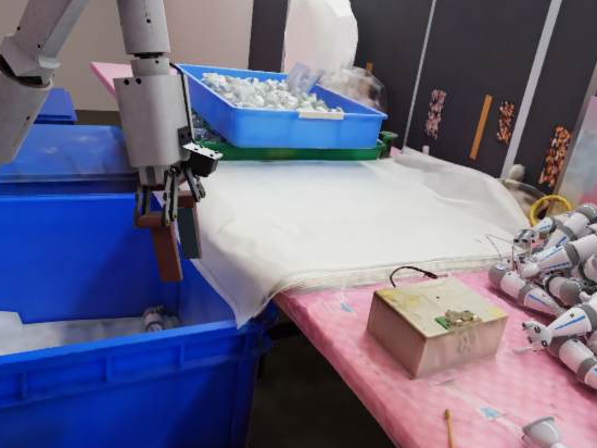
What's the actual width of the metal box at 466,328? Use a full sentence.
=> Measured across, the metal box at 466,328 comes to 15 centimeters.
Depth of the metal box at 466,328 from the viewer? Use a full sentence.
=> From the viewpoint of this photo, the metal box at 466,328 is 53 centimeters away.
